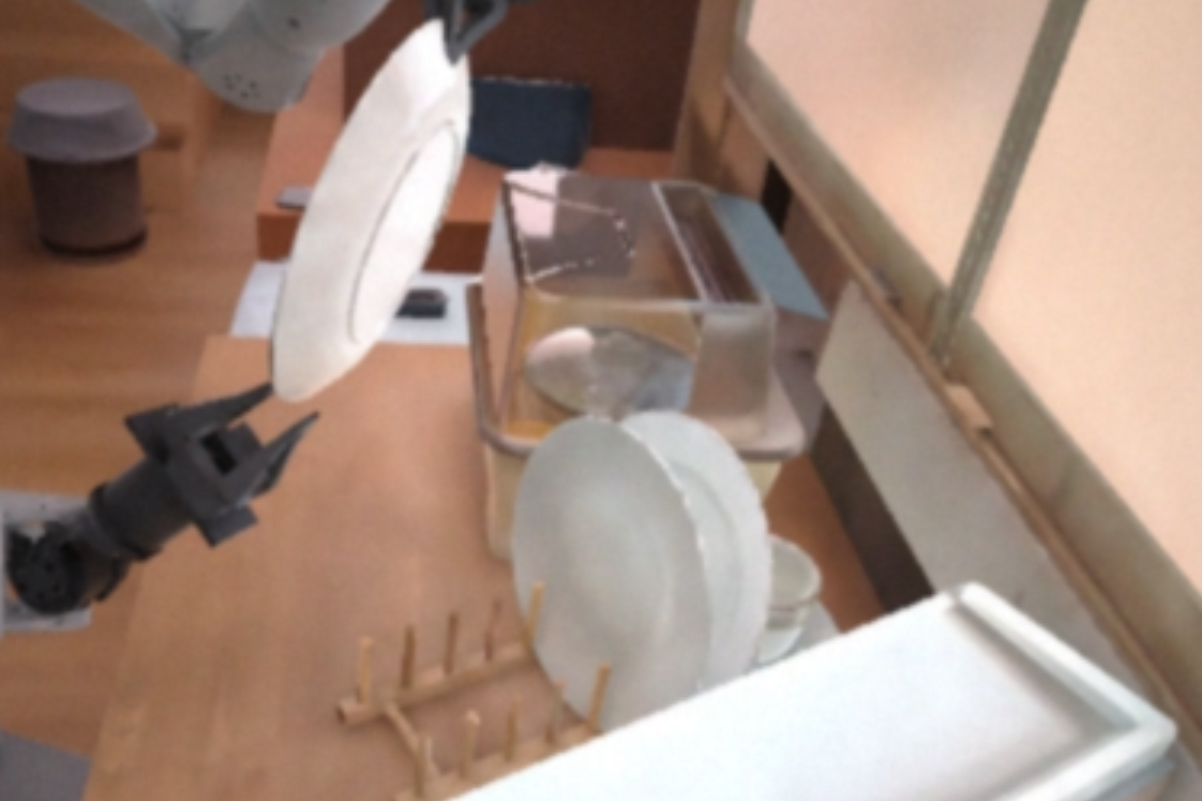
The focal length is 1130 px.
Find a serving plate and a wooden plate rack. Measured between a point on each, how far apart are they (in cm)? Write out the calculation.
Serving plate: at (400, 139), depth ≈ 62.7 cm
Wooden plate rack: at (393, 693), depth ≈ 93.3 cm
Offset across the image ≈ 36.3 cm
Depth offset = 93.3 - 62.7 = 30.6 cm
Distance = √(offset across the image² + depth offset²) = √(36.3² + 30.6²) = 47.5 cm
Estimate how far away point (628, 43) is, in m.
2.156
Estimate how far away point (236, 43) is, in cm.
103.2
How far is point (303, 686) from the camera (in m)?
0.952
